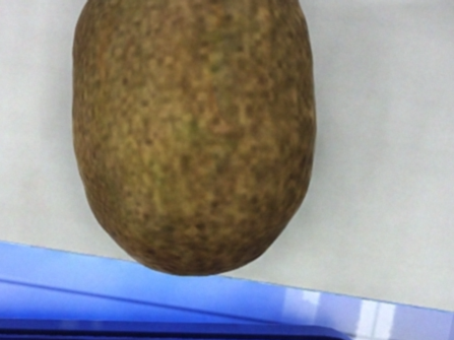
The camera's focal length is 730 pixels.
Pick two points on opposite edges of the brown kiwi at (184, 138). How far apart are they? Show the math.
Actual size ≈ 4.9 cm
Edges: (72, 138), (316, 138)
Size in the image = 316 - 72 = 244 px
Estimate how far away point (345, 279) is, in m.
0.19
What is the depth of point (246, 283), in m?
0.95
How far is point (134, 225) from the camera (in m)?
0.14
